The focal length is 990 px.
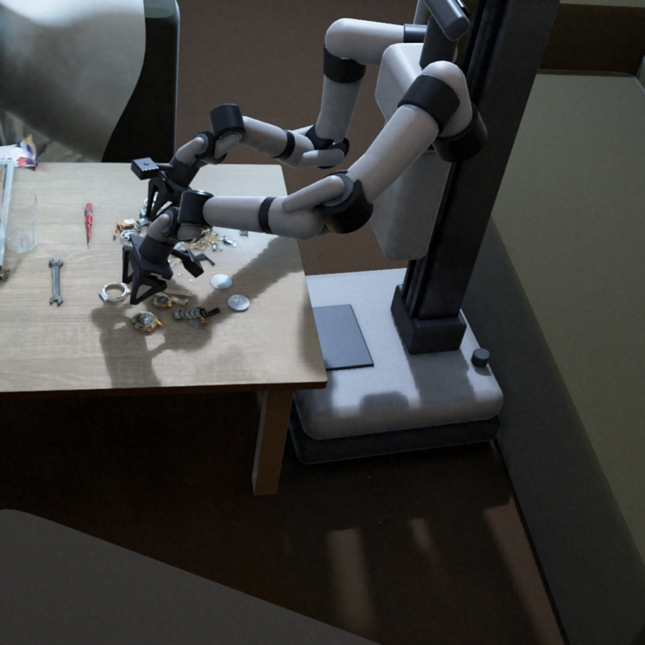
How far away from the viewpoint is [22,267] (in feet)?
6.498

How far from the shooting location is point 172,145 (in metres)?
2.820

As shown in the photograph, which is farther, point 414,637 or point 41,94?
point 41,94

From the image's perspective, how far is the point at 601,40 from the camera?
2.899m

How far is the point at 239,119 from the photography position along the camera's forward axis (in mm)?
1912

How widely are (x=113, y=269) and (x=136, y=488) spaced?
49.2cm

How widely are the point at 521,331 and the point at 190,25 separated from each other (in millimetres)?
2020

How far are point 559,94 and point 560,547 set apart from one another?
54.20 inches

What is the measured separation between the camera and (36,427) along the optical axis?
2.237 meters

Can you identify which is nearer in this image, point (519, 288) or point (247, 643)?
point (247, 643)

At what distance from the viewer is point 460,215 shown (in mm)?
2033

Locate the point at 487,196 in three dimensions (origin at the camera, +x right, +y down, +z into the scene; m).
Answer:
(0.336, -0.257, 2.012)

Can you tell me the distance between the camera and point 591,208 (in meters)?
2.439

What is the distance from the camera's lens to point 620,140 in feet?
8.800

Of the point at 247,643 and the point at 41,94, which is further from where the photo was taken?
the point at 41,94

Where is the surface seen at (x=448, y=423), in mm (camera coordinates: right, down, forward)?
(285, 229, 2237)

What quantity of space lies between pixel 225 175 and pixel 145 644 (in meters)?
1.372

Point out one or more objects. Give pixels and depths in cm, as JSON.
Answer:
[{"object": "silver watch case", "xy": [119, 290], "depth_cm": 195.7}, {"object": "clear cup", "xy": [14, 222], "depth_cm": 194.3}, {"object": "colorful white packet", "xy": [17, 152], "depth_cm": 224.1}, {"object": "large watch case", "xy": [138, 323], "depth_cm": 189.7}]
